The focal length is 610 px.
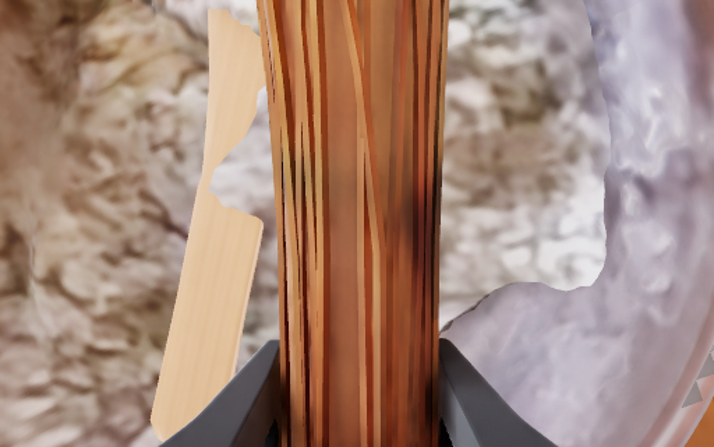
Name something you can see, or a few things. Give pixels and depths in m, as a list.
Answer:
- light wooden spatula [202, 355]: 0.208 m

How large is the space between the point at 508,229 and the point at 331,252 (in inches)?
5.36

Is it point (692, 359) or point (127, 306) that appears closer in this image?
point (692, 359)

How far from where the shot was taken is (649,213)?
196 millimetres

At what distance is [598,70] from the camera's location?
21.0cm

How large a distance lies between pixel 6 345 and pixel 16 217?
4.8 cm

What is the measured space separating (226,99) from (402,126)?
0.410 feet

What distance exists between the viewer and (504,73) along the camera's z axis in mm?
204

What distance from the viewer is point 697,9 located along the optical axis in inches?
6.70

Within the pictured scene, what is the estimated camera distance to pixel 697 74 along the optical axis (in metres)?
0.176

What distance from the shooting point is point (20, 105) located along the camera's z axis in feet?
0.753

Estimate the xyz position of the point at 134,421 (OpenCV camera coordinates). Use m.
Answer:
(-0.086, 0.076, 0.235)

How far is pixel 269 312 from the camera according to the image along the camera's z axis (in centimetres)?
21.6

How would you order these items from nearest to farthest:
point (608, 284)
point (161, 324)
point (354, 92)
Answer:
point (354, 92), point (608, 284), point (161, 324)

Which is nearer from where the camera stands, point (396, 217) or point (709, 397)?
point (396, 217)

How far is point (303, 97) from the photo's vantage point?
0.092m

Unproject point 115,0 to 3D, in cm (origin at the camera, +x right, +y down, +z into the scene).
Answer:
(-9.0, -8.2, 22.5)

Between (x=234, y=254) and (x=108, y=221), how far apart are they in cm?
5.1
